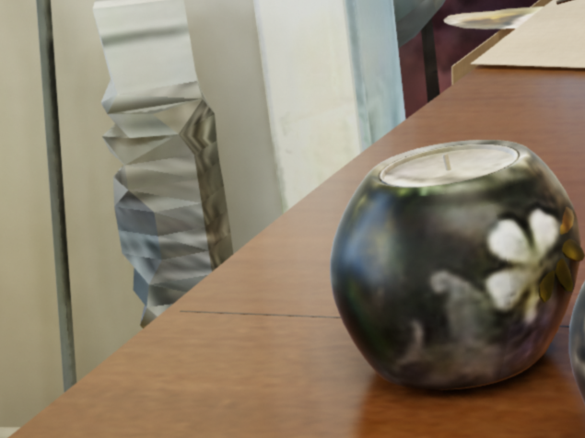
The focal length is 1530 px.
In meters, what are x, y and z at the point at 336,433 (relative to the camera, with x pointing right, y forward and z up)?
(0.011, 0.376, -0.053)

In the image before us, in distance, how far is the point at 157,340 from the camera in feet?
1.48

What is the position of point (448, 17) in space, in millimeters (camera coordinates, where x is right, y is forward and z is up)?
(94, 920, 121)

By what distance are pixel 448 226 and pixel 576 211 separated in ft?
0.54

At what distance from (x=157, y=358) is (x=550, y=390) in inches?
4.58

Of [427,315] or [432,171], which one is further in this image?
[432,171]

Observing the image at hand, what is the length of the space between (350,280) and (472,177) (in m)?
0.04

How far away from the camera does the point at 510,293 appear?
14.76 inches

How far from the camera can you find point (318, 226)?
54.4cm

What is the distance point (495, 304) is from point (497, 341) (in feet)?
0.04

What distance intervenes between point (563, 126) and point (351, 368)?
0.26 m

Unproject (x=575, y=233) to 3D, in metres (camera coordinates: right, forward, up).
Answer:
(0.073, 0.393, -0.004)

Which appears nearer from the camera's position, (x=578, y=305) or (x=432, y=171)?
(x=578, y=305)

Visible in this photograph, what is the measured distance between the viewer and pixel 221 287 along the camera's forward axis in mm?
492

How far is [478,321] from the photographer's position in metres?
0.38

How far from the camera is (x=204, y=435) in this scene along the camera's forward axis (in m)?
0.38

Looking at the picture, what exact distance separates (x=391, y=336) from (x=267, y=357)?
58 millimetres

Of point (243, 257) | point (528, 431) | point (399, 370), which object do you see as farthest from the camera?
point (243, 257)

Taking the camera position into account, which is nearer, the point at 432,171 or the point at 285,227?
the point at 432,171

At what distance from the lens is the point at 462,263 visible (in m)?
0.37

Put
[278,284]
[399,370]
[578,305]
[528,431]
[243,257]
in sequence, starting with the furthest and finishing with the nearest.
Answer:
[243,257], [278,284], [399,370], [528,431], [578,305]

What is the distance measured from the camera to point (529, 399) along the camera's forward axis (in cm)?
38.2

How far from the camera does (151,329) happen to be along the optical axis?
462 mm
